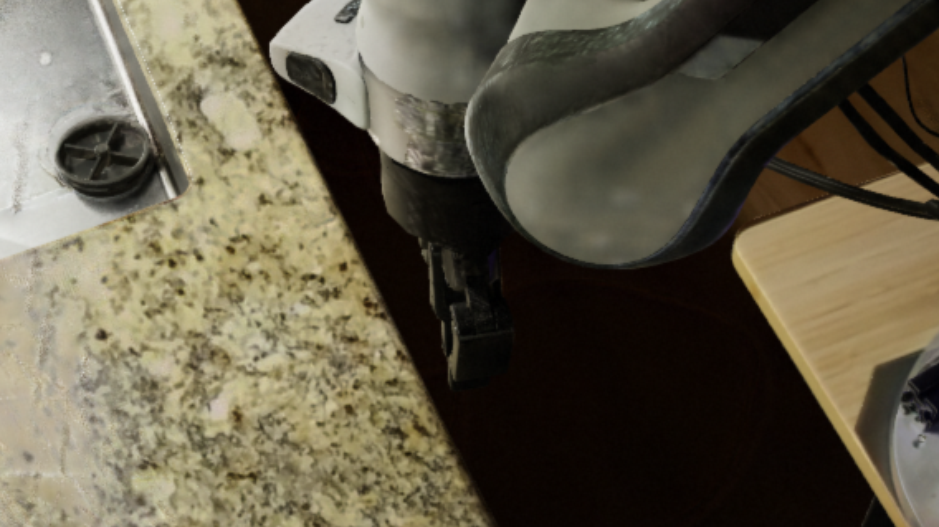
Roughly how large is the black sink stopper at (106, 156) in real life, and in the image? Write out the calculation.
True size ≈ 8.3 cm
Endpoints: (54, 156), (150, 156)
Apparent size = 150 - 54 = 96 px
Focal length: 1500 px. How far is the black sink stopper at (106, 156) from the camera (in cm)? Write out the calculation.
Distance from the camera = focal length * true size / apparent size = 1500 * 8.3 / 96 = 129.7 cm
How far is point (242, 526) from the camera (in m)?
0.95
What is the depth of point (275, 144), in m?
1.12
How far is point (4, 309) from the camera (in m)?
1.05
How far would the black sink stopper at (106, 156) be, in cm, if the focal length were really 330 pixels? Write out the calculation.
Distance from the camera = focal length * true size / apparent size = 330 * 8.3 / 96 = 28.5 cm
